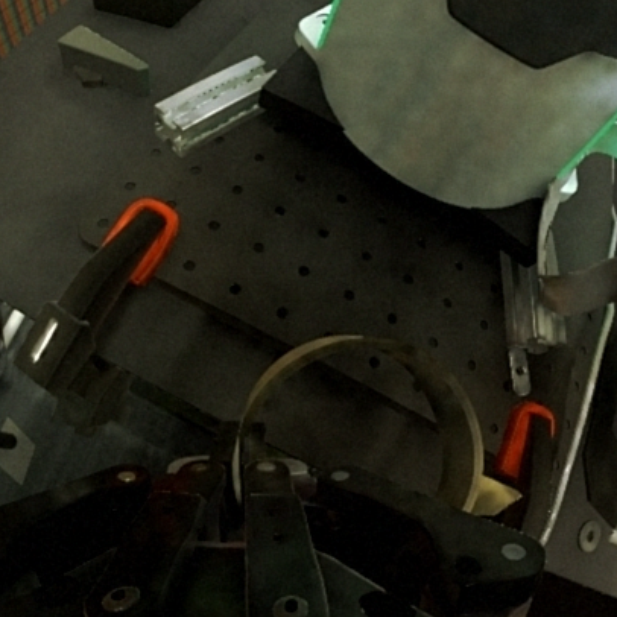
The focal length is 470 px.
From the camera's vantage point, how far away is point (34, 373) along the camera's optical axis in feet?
0.520

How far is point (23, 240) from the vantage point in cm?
22.0

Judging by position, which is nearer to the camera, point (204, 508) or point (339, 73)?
point (204, 508)

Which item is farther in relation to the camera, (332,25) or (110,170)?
(110,170)

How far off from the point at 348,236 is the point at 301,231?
0.025 meters

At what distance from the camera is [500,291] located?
262 mm

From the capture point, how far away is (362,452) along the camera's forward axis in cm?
22.5

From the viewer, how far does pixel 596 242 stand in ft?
0.987

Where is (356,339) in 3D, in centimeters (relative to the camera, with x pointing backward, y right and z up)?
(-14.6, 1.5, -1.0)

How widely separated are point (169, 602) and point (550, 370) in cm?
25.6

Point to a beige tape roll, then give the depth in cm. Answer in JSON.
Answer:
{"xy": [461, 456], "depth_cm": 15.2}

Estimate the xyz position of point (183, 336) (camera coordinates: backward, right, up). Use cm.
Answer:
(-22.3, -6.1, -1.3)

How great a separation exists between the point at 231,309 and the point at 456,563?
0.167 meters

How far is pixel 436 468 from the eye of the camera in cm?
23.1

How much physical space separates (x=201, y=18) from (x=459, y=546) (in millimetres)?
363

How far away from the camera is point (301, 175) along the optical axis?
0.842 feet

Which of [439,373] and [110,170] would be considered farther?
[110,170]

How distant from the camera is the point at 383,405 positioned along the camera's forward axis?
0.236 meters
